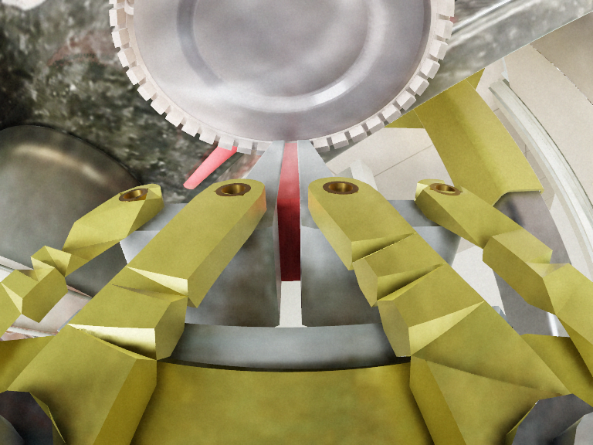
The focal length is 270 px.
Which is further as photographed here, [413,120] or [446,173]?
[446,173]

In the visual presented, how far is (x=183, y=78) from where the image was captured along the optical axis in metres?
0.08

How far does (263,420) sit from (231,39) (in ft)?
0.29

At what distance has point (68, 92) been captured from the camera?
8.9cm

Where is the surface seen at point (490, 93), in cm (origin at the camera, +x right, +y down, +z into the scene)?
(101.2, -67.0, 105.2)

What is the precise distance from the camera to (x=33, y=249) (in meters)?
0.08

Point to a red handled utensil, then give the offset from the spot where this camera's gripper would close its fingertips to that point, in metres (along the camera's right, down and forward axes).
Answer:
[210,161], offset (-0.046, -0.012, 0.036)

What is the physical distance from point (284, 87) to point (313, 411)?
92 mm

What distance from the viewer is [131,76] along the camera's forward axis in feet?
0.24

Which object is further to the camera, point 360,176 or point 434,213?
point 360,176

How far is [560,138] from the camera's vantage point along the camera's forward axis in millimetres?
644

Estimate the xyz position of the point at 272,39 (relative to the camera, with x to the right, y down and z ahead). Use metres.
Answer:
(-0.007, -0.056, 0.070)

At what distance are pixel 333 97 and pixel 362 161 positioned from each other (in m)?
1.49

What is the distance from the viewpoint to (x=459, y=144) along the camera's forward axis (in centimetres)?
50.2

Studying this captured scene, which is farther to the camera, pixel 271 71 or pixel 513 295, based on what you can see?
pixel 513 295

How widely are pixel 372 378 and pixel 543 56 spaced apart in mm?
1039

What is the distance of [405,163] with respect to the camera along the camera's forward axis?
153.0 centimetres

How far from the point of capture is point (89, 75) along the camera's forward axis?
0.09 metres
